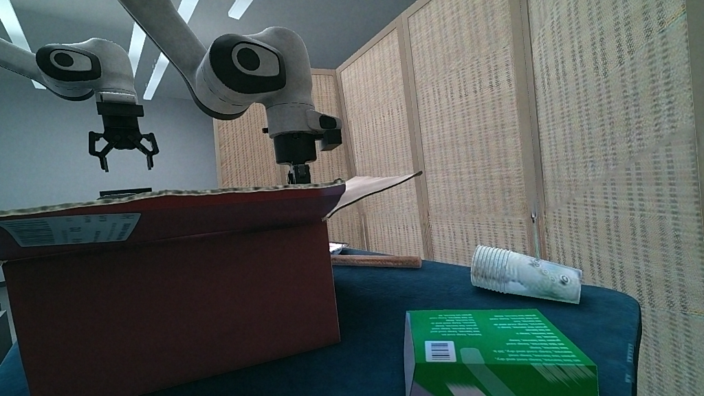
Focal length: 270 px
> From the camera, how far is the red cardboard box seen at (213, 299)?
0.323 m
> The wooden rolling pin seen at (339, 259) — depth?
0.702 m
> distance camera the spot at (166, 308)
0.310 m
